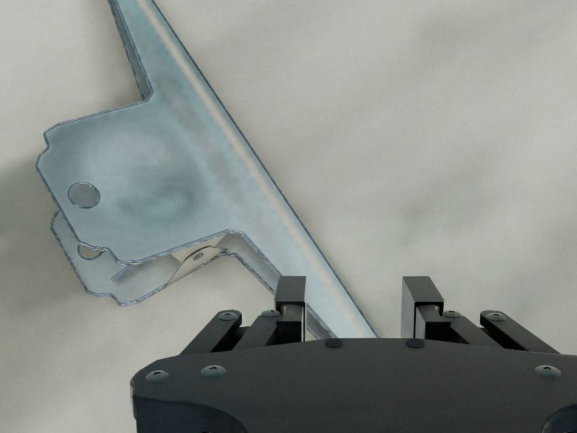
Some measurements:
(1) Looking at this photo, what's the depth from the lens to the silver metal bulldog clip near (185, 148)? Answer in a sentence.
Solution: The range from the camera to the silver metal bulldog clip near (185, 148) is 23 cm.
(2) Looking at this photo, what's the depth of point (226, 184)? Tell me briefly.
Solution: The range from the camera to point (226, 184) is 24 cm.
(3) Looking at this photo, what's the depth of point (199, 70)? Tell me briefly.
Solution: The range from the camera to point (199, 70) is 26 cm.
